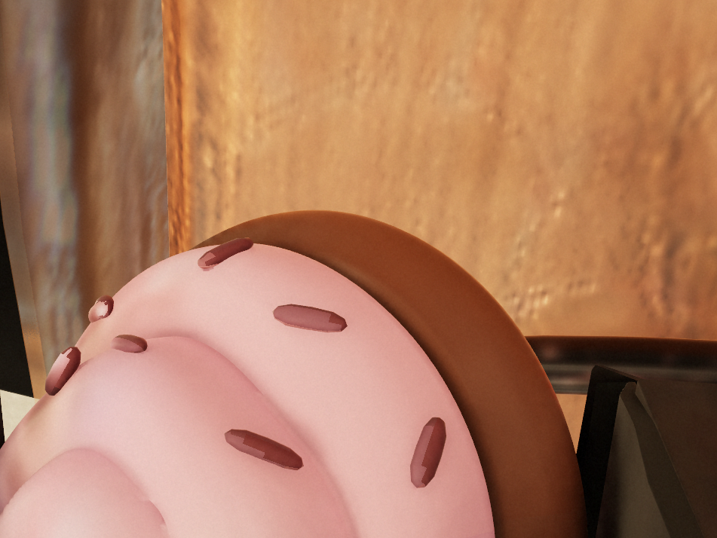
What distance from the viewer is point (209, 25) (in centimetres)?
16.5

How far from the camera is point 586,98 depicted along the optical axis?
0.156m

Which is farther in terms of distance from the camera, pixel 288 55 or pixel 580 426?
pixel 580 426

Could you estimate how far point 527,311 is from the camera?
18.0 centimetres

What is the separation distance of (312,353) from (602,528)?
29mm

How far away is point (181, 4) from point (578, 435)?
0.111 m

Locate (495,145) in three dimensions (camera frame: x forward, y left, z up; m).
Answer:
(0.164, -0.023, 0.021)

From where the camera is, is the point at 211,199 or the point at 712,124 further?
the point at 211,199

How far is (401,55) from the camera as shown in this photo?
0.159 meters

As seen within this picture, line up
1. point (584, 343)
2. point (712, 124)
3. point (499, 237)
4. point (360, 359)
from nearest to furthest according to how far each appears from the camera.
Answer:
point (360, 359)
point (584, 343)
point (712, 124)
point (499, 237)

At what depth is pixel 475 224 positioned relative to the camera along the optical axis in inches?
6.81

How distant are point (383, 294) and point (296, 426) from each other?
1.3 centimetres

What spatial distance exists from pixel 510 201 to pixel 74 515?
0.403 feet

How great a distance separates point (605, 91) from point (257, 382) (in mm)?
106

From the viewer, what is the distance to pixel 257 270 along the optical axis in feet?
0.233

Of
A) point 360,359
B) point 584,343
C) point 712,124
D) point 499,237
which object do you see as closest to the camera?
point 360,359

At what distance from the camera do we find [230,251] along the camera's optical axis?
0.240 ft

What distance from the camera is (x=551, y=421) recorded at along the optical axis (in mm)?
68

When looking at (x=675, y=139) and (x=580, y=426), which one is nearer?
(x=675, y=139)

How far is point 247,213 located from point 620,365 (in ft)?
0.267

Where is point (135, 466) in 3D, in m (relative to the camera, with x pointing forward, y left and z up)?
(0.060, 0.014, -0.012)

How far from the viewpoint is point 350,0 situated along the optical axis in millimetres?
156

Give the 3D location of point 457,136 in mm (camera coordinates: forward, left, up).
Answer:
(165, -17, 23)
